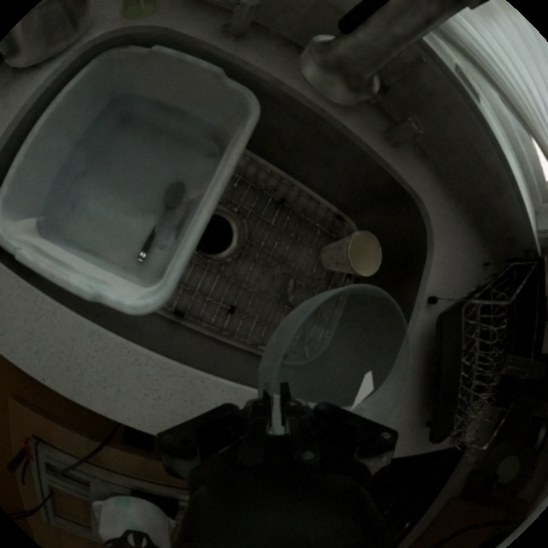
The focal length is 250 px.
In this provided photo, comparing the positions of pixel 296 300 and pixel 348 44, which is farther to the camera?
pixel 296 300

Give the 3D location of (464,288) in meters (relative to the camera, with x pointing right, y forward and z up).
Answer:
(0.453, 0.466, -0.036)

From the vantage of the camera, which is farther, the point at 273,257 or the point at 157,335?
the point at 273,257

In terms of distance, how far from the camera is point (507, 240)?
482 millimetres

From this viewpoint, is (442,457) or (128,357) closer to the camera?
(128,357)

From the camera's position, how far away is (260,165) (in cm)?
50.4

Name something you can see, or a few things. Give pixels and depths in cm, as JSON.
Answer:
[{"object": "dish drying rack", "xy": [467, 370], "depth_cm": 38.4}, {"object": "white dish tub", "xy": [129, 200], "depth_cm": 34.0}, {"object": "sink grid", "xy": [336, 216], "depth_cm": 57.6}, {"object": "tap spout", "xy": [338, 61], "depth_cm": 9.6}]

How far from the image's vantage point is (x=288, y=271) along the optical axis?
55.4 centimetres

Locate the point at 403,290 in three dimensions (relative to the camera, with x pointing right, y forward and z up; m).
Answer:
(0.258, 0.445, -0.033)

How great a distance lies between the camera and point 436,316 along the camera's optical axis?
41.3 centimetres

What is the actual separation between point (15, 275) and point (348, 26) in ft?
1.227

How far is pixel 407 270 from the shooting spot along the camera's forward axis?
0.458 meters

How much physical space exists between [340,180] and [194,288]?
1.215 feet

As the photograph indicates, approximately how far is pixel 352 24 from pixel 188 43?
341 millimetres

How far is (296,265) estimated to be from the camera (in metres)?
0.561

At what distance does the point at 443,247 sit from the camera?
16.75 inches

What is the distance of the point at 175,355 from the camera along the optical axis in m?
0.273

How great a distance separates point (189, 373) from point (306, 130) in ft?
1.346
